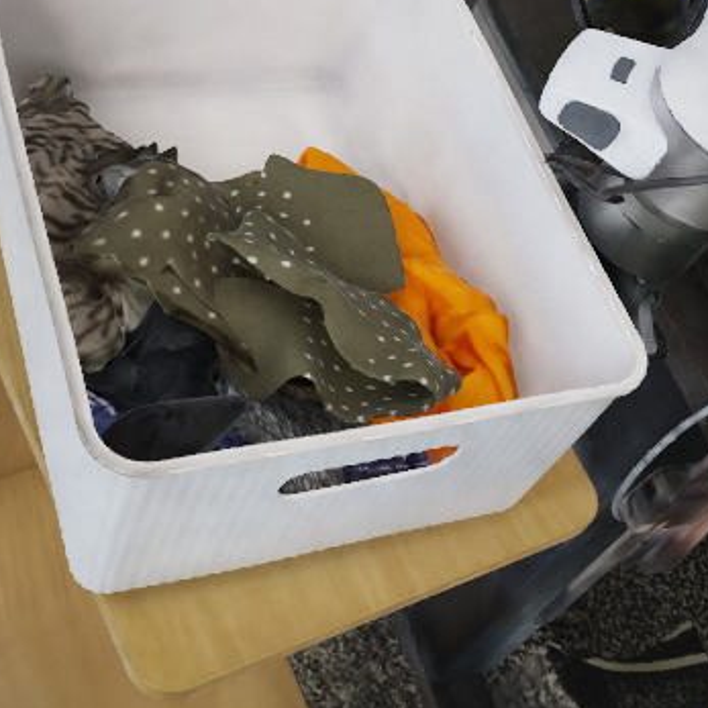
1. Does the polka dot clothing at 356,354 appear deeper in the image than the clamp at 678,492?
no
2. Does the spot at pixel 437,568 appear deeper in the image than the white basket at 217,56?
no
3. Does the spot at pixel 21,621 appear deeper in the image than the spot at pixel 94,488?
yes
